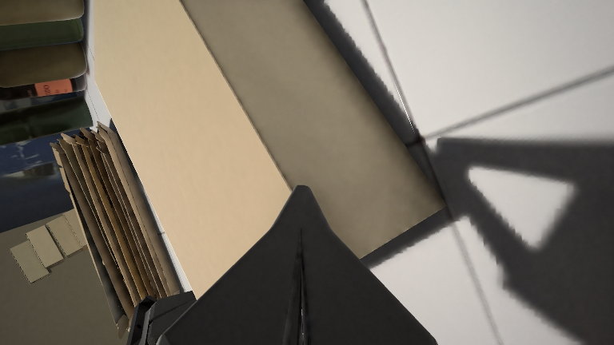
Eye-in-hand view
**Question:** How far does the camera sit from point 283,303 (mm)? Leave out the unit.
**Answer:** 67

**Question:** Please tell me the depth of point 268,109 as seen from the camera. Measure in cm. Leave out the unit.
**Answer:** 14.8

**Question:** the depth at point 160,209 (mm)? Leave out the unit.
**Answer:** 262

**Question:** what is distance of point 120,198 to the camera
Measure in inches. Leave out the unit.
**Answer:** 26.4

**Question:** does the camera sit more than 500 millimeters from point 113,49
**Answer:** No

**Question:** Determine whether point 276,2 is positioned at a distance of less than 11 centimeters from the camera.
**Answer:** No

